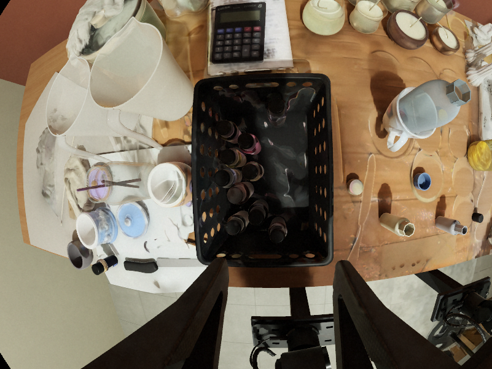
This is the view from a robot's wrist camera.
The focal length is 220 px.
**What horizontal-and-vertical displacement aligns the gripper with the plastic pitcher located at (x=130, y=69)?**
The sideways and vertical offset from the gripper's axis to the plastic pitcher located at (x=130, y=69) is 25.2 cm left and 9.8 cm up.

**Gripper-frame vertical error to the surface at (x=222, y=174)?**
In the gripper's frame, the vertical correction needed to align with the surface at (x=222, y=174) is 5.8 cm down.

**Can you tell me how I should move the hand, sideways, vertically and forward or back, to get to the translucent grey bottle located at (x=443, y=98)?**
For the tool tip to get to the translucent grey bottle located at (x=443, y=98), move it 18.4 cm right, 6.6 cm up and 15.7 cm forward.

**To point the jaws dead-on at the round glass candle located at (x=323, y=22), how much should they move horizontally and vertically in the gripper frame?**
The in-plane displacement from the gripper axis to the round glass candle located at (x=323, y=22) amounts to 7.1 cm right and 16.2 cm up.

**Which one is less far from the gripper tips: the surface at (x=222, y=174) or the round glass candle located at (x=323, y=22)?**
Of the surface at (x=222, y=174) and the round glass candle located at (x=323, y=22), the one closer to the gripper's fingertips is the surface at (x=222, y=174).

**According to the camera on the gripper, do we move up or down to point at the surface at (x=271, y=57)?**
In the camera picture, the jaws need to travel toward the surface at (x=271, y=57) by going up.

